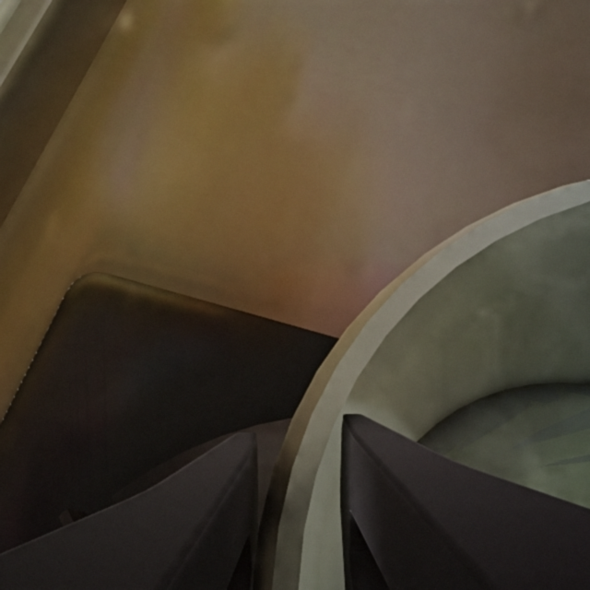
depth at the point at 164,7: 14.7 inches
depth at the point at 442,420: 6.9 inches
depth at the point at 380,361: 4.5 inches
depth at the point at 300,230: 11.8 inches
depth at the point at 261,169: 12.5 inches
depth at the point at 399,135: 12.1 inches
